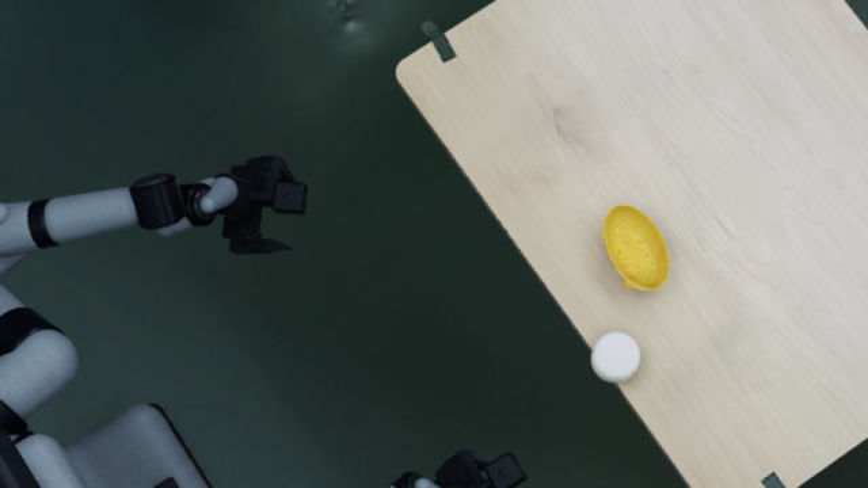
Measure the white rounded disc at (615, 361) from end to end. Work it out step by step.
True size ≈ 6.7 cm
Endpoints: (615, 332), (615, 381)
Size in the image = 381 − 332 = 49 px
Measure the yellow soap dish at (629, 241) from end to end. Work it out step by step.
True size ≈ 12.5 cm
Endpoints: (615, 206), (656, 288)
Size in the image = √((656 − 615)² + (288 − 206)²) = 92 px
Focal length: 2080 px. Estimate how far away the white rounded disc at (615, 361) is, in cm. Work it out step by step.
Depth = focal length × true size ÷ size in the image = 2080 × 6.7 ÷ 49 = 284.4 cm
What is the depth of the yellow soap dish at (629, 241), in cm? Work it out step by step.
Depth = focal length × true size ÷ size in the image = 2080 × 12.5 ÷ 92 = 282.6 cm
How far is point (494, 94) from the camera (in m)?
2.929
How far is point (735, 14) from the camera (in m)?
2.968
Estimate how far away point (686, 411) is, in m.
2.808
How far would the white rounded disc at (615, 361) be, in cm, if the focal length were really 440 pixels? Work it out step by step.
Depth = focal length × true size ÷ size in the image = 440 × 6.7 ÷ 49 = 60.2 cm
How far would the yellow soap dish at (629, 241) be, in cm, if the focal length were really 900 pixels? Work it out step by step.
Depth = focal length × true size ÷ size in the image = 900 × 12.5 ÷ 92 = 122.3 cm
